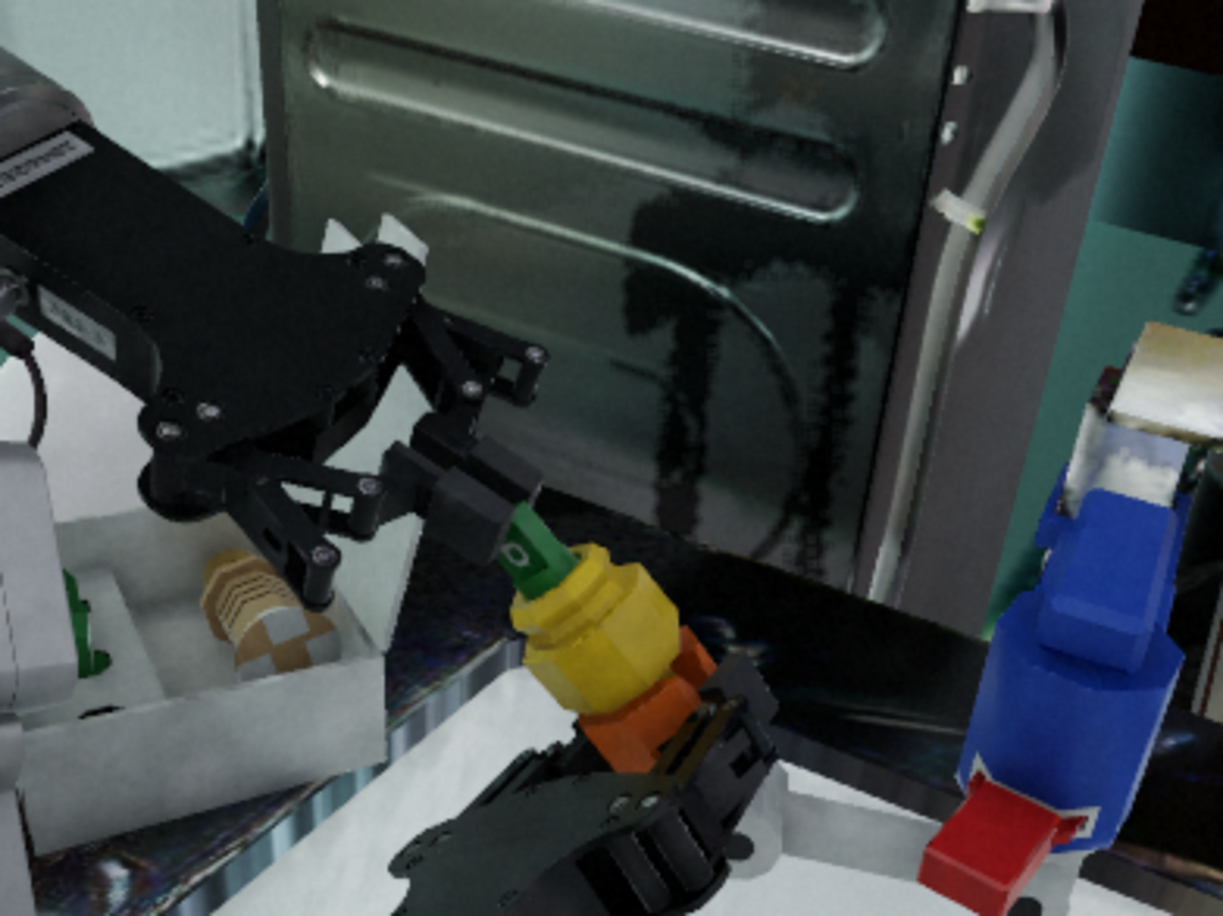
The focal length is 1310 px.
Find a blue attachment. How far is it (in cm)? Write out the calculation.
Pixel: (1058, 695)
Opposite edges: (995, 632), (1172, 691)
Size in the image = sqrt((1172 - 995)^2 + (691 - 632)^2) = 187 px
Physical size: about 4.4 cm
Distance = focal length * physical size / size in the image = 1310 * 4.4 / 187 = 30.8 cm
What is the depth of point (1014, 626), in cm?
32.5
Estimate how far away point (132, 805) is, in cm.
41.6
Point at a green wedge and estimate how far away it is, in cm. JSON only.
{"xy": [539, 558], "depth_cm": 32.0}
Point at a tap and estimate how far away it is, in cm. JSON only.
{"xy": [1149, 439], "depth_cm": 45.9}
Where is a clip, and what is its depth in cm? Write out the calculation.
Pixel: (993, 823)
Opposite edges: (951, 817), (1034, 871)
Size in the image = sqrt((1034 - 951)^2 + (871 - 817)^2) = 99 px
Physical size: about 2.3 cm
Distance = focal length * physical size / size in the image = 1310 * 2.3 / 99 = 30.4 cm
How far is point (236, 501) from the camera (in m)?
0.296
